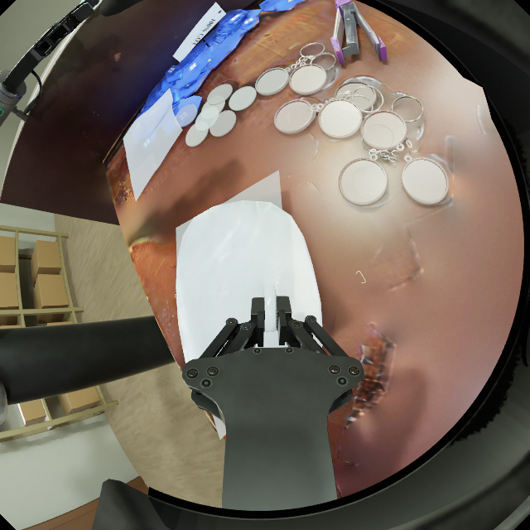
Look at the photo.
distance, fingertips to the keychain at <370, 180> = 123 mm.
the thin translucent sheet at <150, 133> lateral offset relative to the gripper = Left: 170 mm.
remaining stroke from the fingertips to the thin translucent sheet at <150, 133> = 232 mm.
